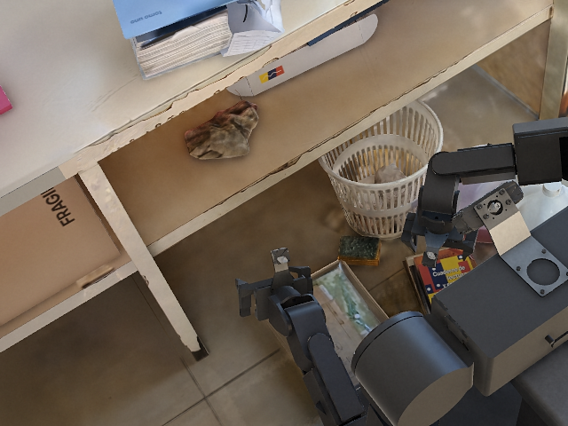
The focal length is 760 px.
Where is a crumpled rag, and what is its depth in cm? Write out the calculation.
Position in the image: (235, 128)
Edge pixels: (189, 153), (258, 120)
Span in the image = sqrt((258 - 189)^2 + (153 - 120)^2) = 76 px
Real span ≈ 16.5 cm
Distance = focal length * real span / span in the image = 760 * 16.5 / 76 = 165.0 cm
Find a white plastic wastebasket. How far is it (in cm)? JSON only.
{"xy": [350, 207], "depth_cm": 178.6}
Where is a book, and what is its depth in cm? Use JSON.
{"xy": [427, 311], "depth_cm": 170.0}
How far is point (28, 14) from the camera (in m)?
1.412
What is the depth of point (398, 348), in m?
0.929
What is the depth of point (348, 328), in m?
1.717
